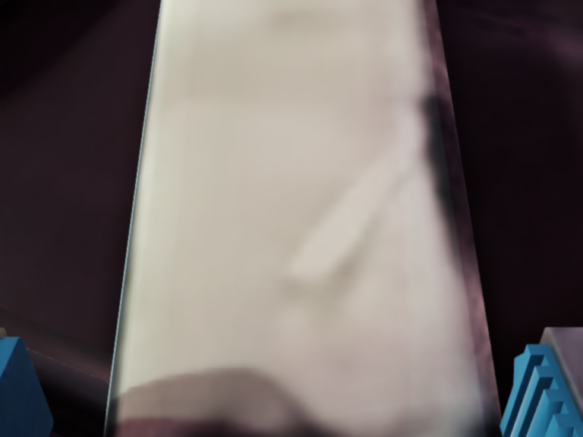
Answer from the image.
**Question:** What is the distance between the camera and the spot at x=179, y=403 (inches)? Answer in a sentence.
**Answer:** From the lens, the spot at x=179, y=403 is about 4.2 in away.

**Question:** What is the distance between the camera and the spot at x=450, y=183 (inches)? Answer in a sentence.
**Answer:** From the lens, the spot at x=450, y=183 is about 5.1 in away.

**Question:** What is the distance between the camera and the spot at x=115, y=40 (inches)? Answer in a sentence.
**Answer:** From the lens, the spot at x=115, y=40 is about 7.2 in away.

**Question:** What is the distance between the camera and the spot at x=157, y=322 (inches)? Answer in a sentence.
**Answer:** From the lens, the spot at x=157, y=322 is about 4.5 in away.

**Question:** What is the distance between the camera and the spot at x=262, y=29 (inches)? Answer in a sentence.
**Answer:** From the lens, the spot at x=262, y=29 is about 6.1 in away.

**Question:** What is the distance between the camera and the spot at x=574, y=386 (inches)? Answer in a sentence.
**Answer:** From the lens, the spot at x=574, y=386 is about 3.4 in away.

